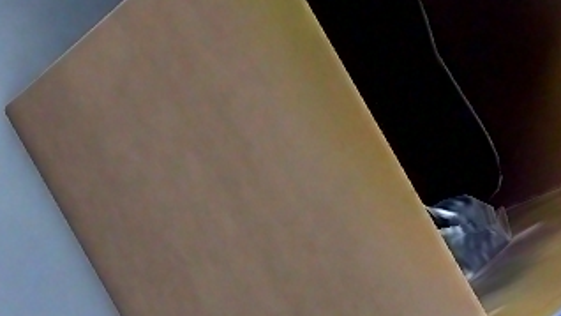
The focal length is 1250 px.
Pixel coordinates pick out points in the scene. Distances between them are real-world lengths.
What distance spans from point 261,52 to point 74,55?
0.20 m

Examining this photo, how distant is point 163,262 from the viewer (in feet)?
3.09

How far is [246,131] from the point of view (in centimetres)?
81.2

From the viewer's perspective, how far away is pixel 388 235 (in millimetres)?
759

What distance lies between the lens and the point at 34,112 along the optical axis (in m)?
0.98

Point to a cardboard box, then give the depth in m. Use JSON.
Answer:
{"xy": [346, 308], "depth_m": 0.815}

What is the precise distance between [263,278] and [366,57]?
25.5 centimetres

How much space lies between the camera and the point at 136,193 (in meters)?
0.93

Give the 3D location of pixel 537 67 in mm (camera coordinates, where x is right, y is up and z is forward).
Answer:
(239, 84, 1154)

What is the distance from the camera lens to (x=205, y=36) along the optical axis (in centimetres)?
80.0

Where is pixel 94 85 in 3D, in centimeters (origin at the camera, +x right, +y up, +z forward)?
(-13.5, 5.3, 90.9)

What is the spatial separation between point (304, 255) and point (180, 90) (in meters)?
0.14

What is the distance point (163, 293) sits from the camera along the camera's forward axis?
95.9 centimetres

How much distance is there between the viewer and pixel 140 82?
2.851ft
